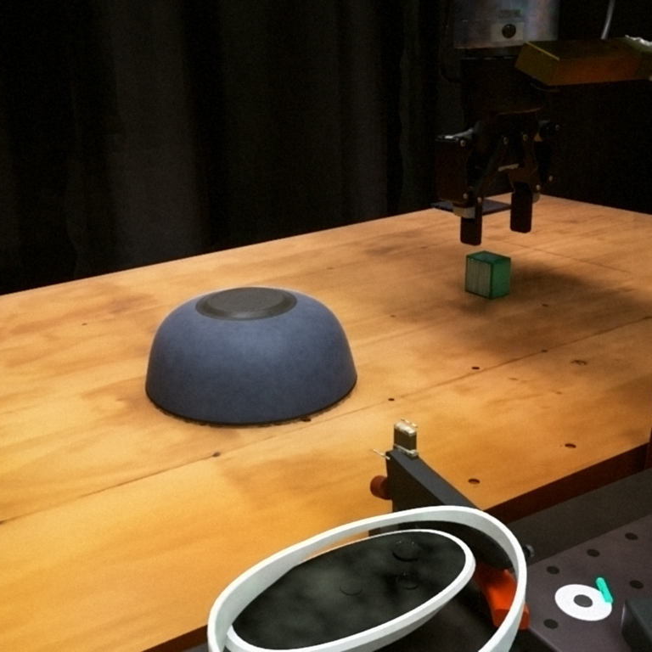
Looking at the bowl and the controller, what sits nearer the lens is the controller.
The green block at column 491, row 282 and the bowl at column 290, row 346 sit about 300 mm from each other.
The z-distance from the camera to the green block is 792 mm.
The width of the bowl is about 154 mm.
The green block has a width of 42 mm.
